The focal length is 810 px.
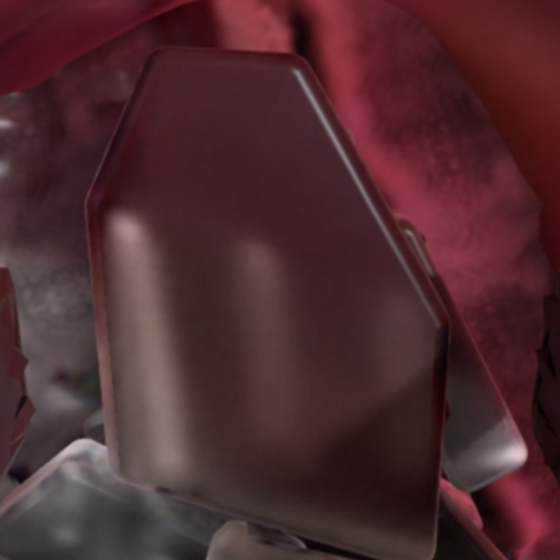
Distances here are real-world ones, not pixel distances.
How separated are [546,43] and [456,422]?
0.041 m

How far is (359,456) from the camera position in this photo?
75 mm

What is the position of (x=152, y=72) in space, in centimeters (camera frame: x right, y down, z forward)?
(-1.1, -1.7, 6.7)

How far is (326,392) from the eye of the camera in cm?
7.3

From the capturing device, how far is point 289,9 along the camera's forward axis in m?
0.093

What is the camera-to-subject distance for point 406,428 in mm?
74

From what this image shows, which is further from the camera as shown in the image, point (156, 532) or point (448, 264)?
point (448, 264)

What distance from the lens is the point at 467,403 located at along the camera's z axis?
0.090 meters

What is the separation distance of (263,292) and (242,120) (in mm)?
15

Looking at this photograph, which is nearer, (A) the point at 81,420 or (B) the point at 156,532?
(B) the point at 156,532

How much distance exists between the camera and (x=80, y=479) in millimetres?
84

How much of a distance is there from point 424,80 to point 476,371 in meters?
0.039

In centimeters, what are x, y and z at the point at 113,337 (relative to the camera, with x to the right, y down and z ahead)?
(-1.5, 0.5, 7.2)

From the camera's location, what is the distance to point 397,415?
0.242 ft

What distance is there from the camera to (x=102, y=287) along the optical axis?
2.80 inches
